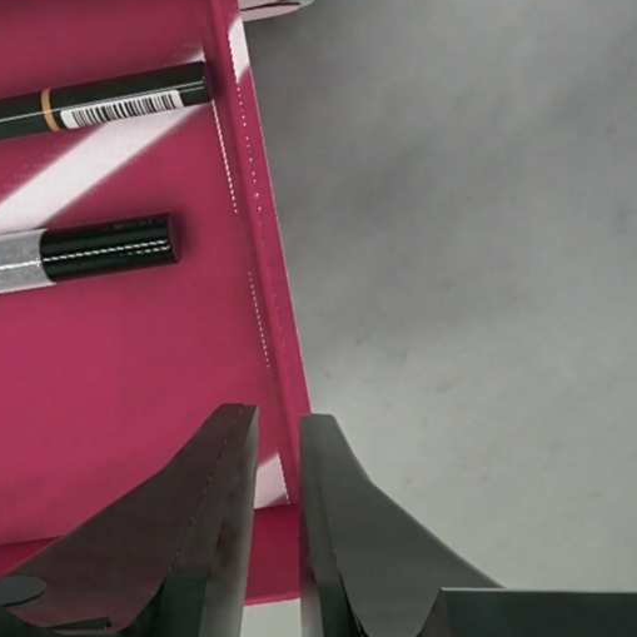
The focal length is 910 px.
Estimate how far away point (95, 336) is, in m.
0.25
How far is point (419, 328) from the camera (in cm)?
38.4
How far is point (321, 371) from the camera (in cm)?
38.9
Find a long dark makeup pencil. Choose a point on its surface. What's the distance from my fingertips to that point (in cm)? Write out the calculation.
Where the fingertips would meet: at (277, 401), depth ~ 14.1 cm
Long dark makeup pencil: at (66, 105), depth ~ 22.5 cm
Ahead = object depth - fingertip depth = 22.5 - 14.1 = 8.4 cm
Right of the fingertips ~ -5.8 cm
Down from the fingertips ~ -6.1 cm
Total distance = sqrt(ahead**2 + right**2 + down**2) = sqrt(8.4**2 + (-5.8)**2 + (-6.1)**2) = 11.9 cm
